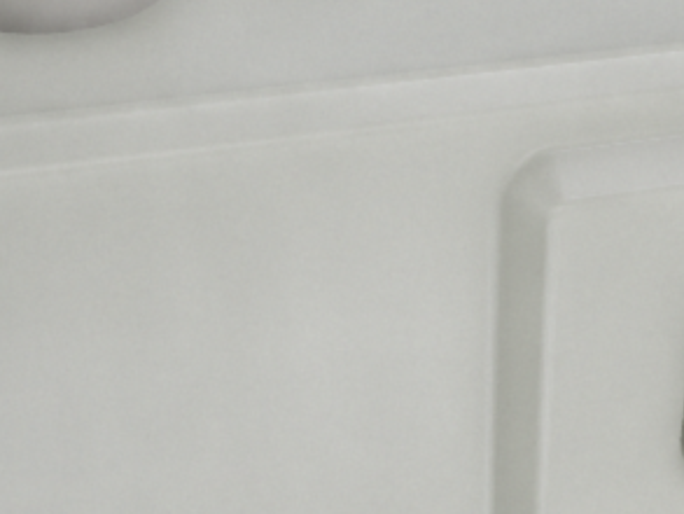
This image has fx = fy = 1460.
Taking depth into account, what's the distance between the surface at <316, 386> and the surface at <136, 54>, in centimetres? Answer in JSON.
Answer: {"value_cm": 2.0}
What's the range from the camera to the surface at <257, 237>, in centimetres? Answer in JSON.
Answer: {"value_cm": 7.5}
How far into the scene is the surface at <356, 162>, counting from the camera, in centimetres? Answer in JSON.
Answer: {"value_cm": 7.4}
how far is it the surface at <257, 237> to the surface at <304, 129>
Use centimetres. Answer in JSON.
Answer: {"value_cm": 0.6}
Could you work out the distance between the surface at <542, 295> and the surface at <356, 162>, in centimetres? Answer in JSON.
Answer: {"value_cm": 1.3}
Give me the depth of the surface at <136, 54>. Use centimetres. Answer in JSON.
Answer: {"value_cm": 7.6}
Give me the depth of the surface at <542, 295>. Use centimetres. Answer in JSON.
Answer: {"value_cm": 7.8}
